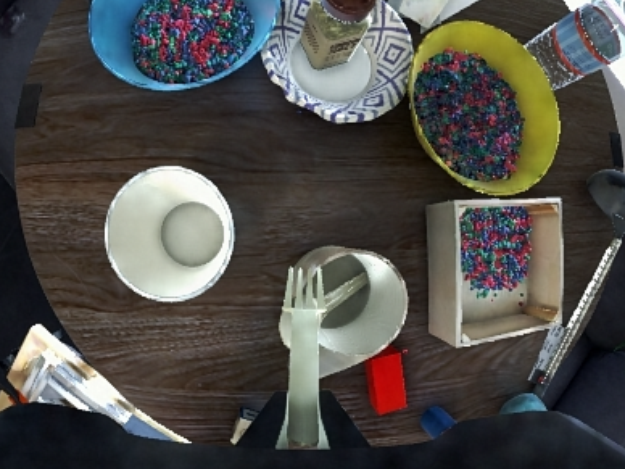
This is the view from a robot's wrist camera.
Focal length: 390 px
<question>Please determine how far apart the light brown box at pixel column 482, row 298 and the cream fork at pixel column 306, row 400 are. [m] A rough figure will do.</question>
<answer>0.33 metres</answer>
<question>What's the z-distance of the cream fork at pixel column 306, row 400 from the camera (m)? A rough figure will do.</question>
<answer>0.12 metres</answer>
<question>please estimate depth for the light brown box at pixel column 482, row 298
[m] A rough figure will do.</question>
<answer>0.39 metres</answer>
